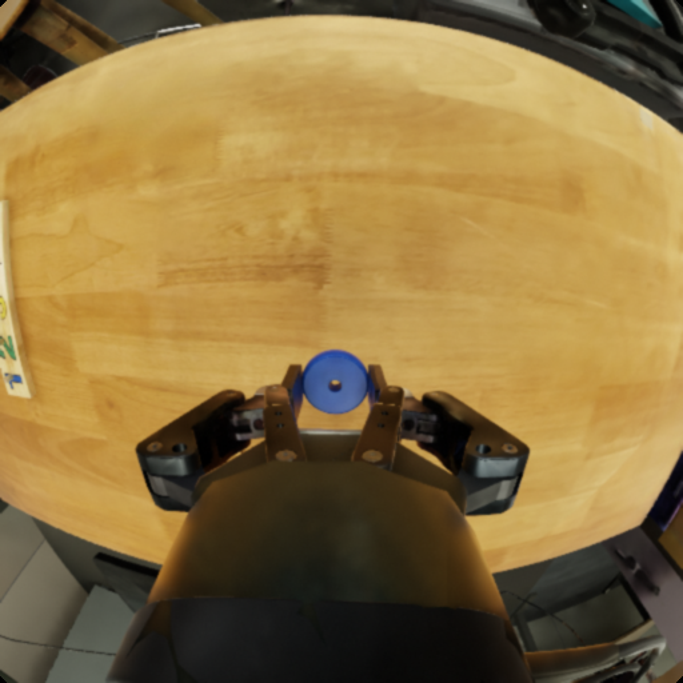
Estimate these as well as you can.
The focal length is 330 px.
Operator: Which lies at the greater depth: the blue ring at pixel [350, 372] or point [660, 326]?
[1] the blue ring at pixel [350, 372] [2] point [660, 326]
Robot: 2
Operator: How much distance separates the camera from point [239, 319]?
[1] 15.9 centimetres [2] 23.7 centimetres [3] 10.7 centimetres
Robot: 2
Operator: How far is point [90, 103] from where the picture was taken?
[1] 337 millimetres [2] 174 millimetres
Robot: 2
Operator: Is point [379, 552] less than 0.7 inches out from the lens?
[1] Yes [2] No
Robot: 2
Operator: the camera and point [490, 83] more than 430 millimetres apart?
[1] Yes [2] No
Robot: 2
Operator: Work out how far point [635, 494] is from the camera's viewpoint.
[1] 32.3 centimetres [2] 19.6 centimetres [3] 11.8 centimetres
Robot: 1
